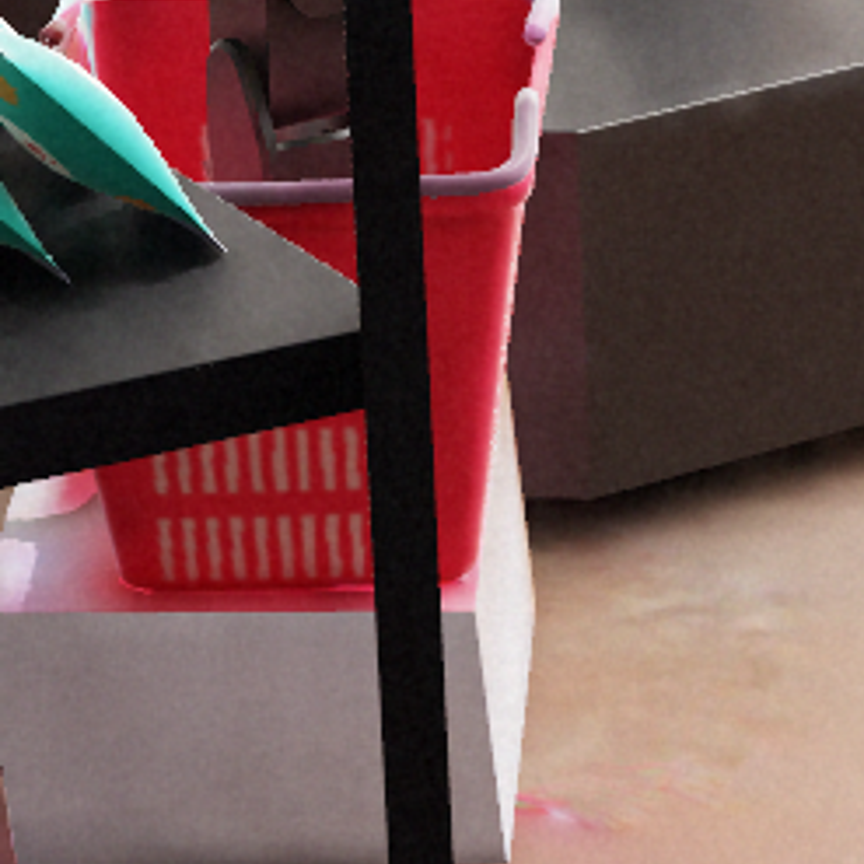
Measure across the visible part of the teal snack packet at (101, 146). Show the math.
Real size ≈ 3.7 cm
Edge pixels: (73, 181), (129, 114)
Size in the image = √((129 − 73)² + (181 − 114)²) = 87 px
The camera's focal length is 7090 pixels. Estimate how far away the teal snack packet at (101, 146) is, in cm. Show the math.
Depth = focal length × real size ÷ size in the image = 7090 × 3.7 ÷ 87 = 301.5 cm
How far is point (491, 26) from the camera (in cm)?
364.1
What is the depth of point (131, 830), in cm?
345.1
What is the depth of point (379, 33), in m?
2.824
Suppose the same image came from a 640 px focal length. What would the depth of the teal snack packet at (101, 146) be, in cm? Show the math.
Depth = focal length × real size ÷ size in the image = 640 × 3.7 ÷ 87 = 27.2 cm
